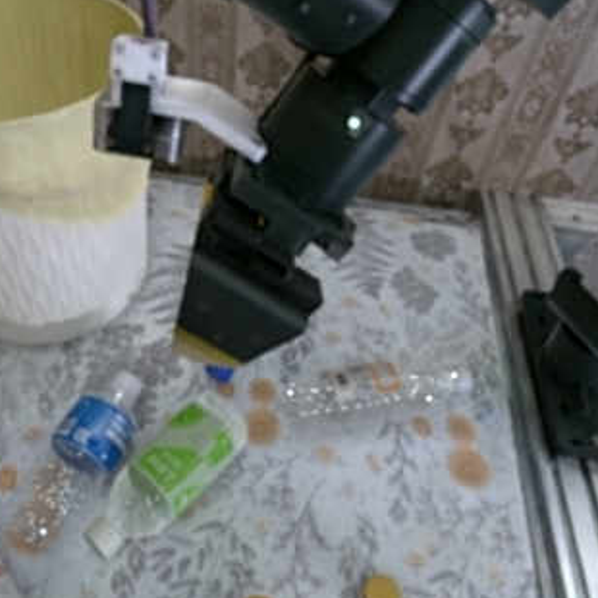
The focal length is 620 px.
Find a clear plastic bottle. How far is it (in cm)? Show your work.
Pixel: (386, 392)
Edges: (289, 406), (455, 379)
Apparent size = sqrt((455 - 289)**2 + (406 - 379)**2) = 168 px
Real size ~ 16.8 cm
Depth = focal length * real size / apparent size = 620 * 16.8 / 168 = 62.0 cm
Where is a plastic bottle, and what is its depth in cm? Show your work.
Pixel: (58, 502)
Edges: (44, 448), (99, 485)
Apparent size = sqrt((99 - 44)**2 + (485 - 448)**2) = 66 px
Real size ~ 5.7 cm
Depth = focal length * real size / apparent size = 620 * 5.7 / 66 = 53.5 cm
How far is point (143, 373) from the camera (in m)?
0.653
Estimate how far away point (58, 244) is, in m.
0.567
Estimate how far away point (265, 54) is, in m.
0.805
